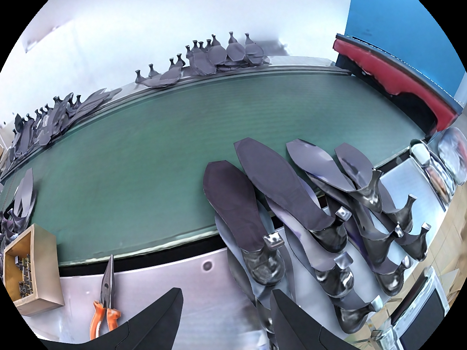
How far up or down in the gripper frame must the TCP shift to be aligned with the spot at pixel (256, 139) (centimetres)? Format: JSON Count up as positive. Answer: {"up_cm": 10.4}
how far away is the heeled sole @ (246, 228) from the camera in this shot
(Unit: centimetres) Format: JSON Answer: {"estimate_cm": 22.2}
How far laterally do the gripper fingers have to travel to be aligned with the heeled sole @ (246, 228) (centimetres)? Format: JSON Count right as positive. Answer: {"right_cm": 2.1}
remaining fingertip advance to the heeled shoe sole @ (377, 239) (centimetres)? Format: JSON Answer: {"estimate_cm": 9.7}
